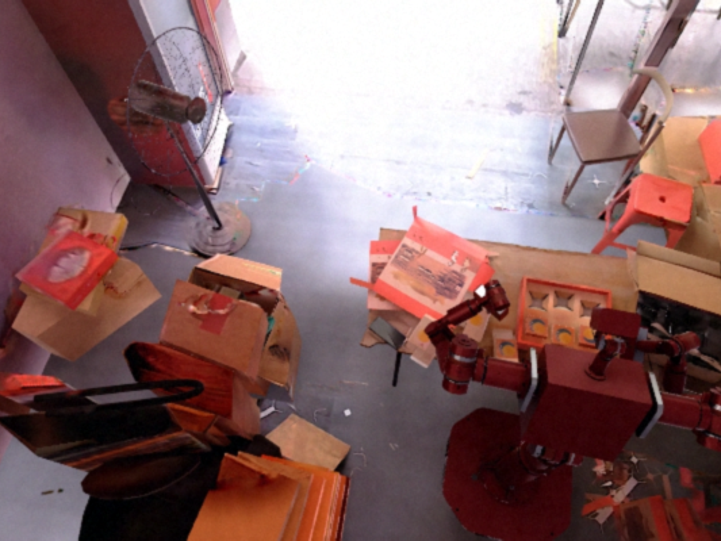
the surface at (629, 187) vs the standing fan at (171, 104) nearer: standing fan at (171, 104)
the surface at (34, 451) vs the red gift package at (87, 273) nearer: surface at (34, 451)
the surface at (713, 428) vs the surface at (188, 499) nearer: surface at (713, 428)
